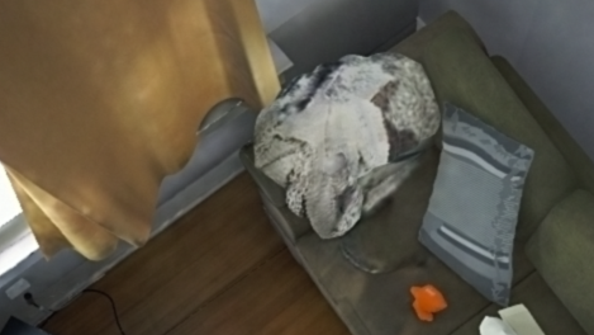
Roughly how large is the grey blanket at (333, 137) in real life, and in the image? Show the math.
Physical span ≈ 55.4 cm
Edges: (286, 192), (405, 57)
Span in the image = √((405 − 286)² + (192 − 57)²) = 180 px
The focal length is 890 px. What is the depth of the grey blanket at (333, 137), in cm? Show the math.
Depth = focal length × physical span / span in the image = 890 × 55.4 / 180 = 273.9 cm
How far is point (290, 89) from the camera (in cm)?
267.7
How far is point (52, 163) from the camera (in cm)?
184.9
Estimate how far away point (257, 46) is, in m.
2.371
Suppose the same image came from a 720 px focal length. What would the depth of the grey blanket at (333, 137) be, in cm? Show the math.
Depth = focal length × physical span / span in the image = 720 × 55.4 / 180 = 221.6 cm
